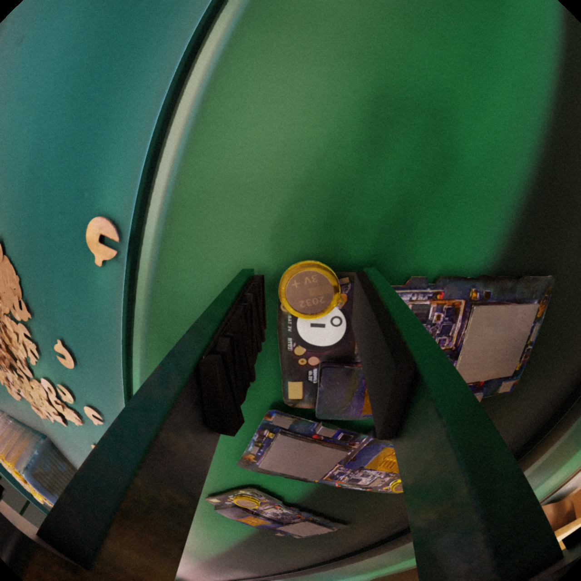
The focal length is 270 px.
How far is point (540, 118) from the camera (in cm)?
6.2
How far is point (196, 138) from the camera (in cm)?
8.1
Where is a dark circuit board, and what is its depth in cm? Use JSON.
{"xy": [299, 454], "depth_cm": 13.0}
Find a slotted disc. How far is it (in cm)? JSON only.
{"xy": [100, 222], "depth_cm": 8.5}
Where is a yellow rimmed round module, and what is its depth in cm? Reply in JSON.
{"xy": [312, 285], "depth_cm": 9.0}
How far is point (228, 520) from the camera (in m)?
0.211
